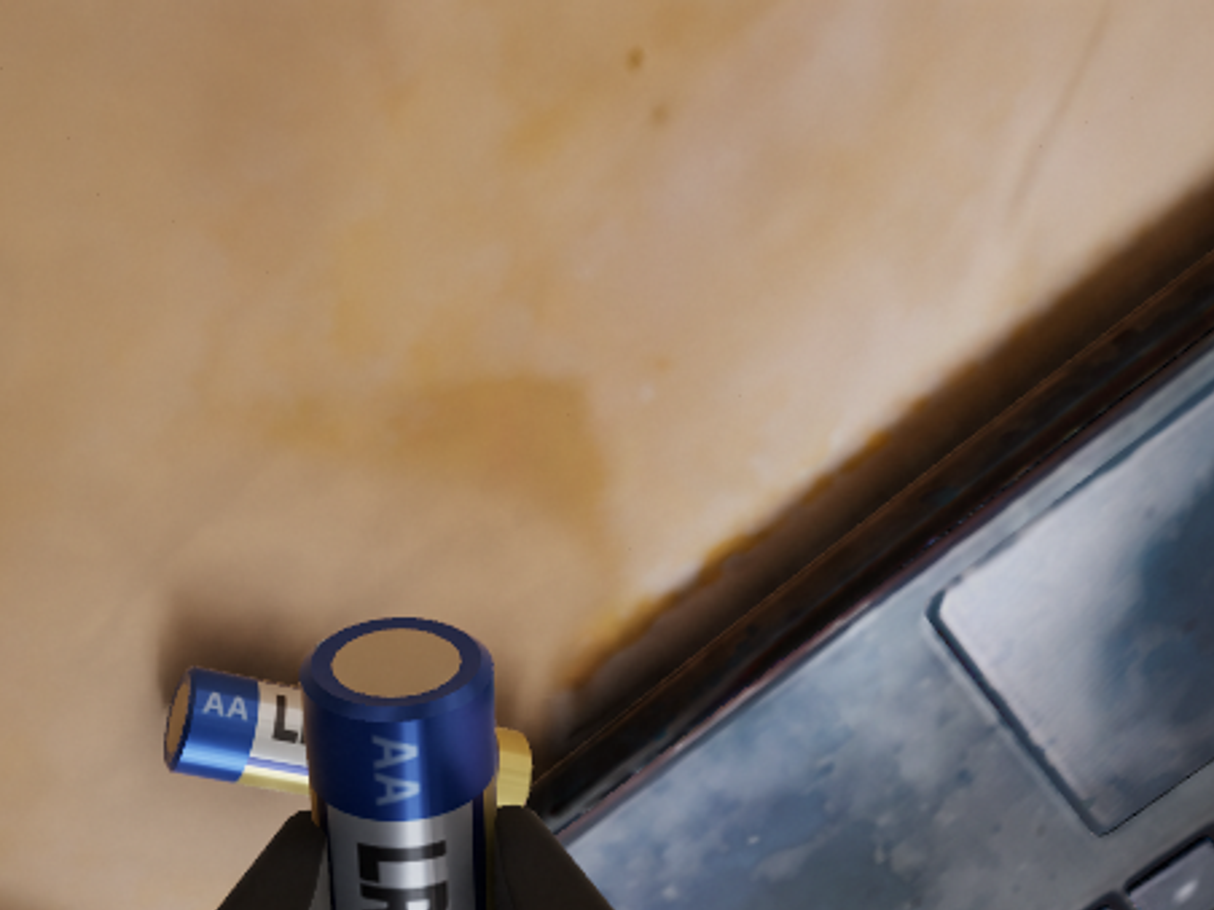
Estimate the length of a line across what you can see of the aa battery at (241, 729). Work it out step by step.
Physical span ≈ 1.4 cm
Endpoints: (232, 783), (251, 676)
Apparent span = √((251 - 232)² + (783 - 676)²) = 109 px
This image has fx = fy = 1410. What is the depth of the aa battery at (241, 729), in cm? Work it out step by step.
Distance = focal length · physical span / apparent span = 1410 · 1.4 / 109 = 18.1 cm
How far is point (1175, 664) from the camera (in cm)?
21.1
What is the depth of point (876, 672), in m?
0.200
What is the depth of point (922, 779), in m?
0.212
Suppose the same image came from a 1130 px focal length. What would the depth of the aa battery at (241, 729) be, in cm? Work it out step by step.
Distance = focal length · physical span / apparent span = 1130 · 1.4 / 109 = 14.5 cm
